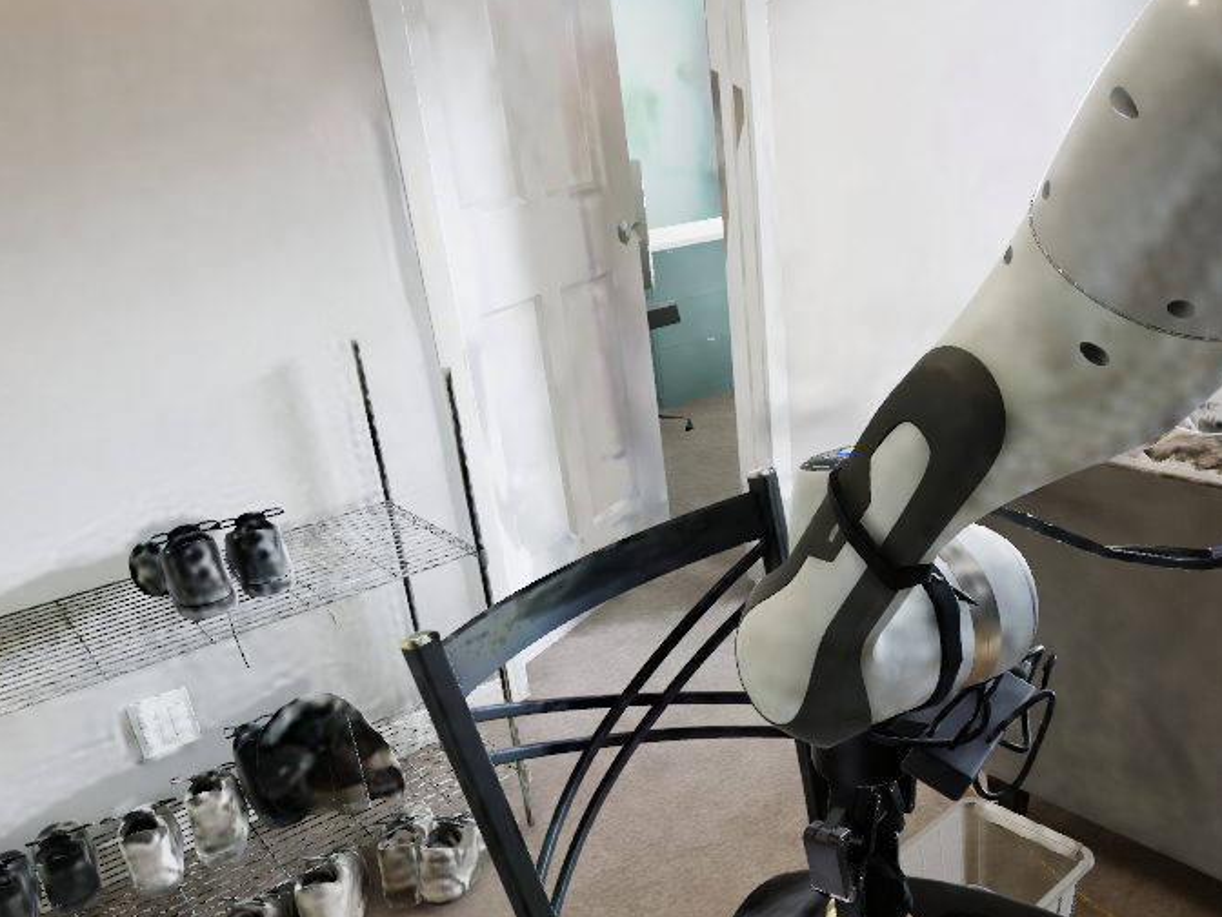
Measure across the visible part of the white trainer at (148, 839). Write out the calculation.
True span ≈ 15.3 cm
Opposite edges: (137, 808), (168, 893)
Apparent span = √((168 − 137)² + (893 − 808)²) = 90 px
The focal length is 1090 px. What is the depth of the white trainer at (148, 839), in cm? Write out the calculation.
Depth = focal length × true span / apparent span = 1090 × 15.3 / 90 = 185.3 cm
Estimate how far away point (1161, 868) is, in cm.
187.3
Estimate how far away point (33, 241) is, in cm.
173.8
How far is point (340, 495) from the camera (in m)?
2.169
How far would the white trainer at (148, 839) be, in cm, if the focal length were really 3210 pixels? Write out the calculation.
Depth = focal length × true span / apparent span = 3210 × 15.3 / 90 = 545.7 cm
